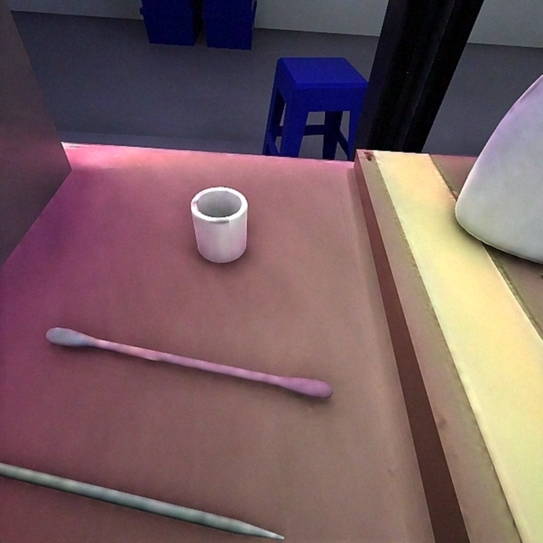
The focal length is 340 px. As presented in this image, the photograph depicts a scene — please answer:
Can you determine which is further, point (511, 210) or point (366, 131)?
point (366, 131)

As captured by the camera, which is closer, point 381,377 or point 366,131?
point 381,377

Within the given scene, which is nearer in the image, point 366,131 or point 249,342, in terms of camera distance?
point 249,342

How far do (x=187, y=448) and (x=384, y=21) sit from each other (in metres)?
0.664

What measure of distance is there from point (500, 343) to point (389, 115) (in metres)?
0.555

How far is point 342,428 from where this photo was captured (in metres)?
0.078

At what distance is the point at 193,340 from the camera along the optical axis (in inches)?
3.55

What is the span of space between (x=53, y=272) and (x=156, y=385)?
5.1 centimetres

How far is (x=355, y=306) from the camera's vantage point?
3.96 inches

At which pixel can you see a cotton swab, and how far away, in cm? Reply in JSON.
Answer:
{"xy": [64, 335], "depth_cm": 8.4}

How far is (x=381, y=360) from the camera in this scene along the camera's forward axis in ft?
0.294

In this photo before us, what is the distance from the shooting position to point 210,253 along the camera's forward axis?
0.346 feet

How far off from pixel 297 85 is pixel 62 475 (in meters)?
1.185

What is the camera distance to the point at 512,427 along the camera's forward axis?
0.067 m

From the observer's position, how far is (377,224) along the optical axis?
11.2cm

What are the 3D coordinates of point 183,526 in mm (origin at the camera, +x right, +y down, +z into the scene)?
(-16, 48, 64)

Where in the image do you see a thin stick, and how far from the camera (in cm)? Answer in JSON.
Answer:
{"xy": [45, 480], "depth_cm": 6.6}

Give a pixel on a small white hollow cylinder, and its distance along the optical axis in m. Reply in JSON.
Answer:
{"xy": [221, 244], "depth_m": 0.102}

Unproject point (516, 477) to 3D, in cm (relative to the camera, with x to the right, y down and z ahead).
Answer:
(4.4, 3.7, 6.1)

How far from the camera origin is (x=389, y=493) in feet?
0.229
